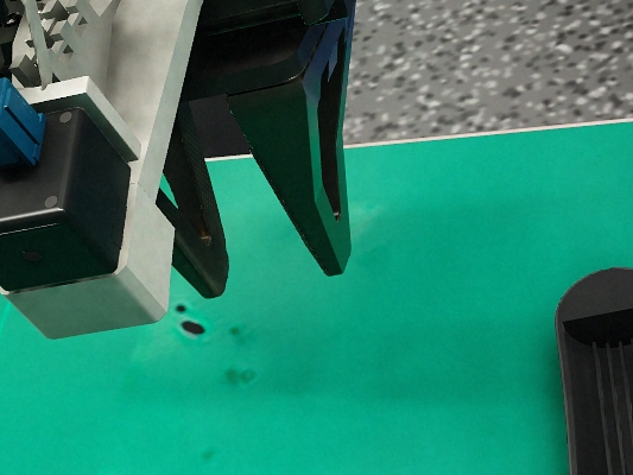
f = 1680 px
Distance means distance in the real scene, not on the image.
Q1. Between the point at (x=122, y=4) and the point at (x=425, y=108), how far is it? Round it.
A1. 165 centimeters

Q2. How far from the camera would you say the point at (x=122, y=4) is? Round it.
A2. 41 centimeters

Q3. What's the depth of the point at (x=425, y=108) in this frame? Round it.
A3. 204 centimeters

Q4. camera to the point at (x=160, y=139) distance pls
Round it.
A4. 38 centimeters

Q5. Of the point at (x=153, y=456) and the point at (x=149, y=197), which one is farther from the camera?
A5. the point at (x=153, y=456)

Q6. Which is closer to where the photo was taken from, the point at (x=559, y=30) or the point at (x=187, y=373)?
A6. the point at (x=187, y=373)

